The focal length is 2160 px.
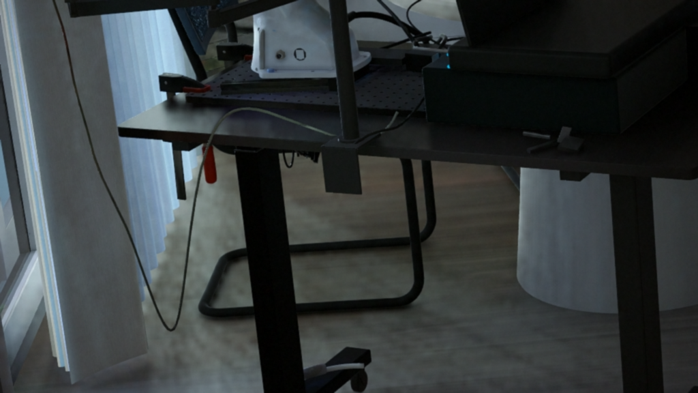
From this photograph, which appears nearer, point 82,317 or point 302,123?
point 302,123

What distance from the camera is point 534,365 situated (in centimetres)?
456.7

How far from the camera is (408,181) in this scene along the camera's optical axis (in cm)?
485.6

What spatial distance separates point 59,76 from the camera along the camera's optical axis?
178.88 inches

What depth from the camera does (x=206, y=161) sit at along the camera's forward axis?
13.157 feet

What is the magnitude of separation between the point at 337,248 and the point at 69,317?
909mm

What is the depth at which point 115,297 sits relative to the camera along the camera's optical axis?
4.750 meters

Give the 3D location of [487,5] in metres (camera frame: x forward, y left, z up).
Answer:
(3.634, -0.234, 0.321)

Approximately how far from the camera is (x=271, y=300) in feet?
13.541

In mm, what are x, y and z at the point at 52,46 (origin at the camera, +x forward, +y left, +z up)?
(4519, 622, 315)

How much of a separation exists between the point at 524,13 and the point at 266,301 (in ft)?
2.623

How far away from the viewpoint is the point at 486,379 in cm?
452.4

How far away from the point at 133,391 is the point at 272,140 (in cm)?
115.8

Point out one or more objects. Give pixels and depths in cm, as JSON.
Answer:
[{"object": "chair", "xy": [412, 217], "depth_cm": 488.4}]

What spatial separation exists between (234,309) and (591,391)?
3.231ft

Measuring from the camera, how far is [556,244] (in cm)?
483.1

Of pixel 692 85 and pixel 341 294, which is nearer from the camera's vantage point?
pixel 692 85

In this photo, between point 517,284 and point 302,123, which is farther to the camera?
point 517,284
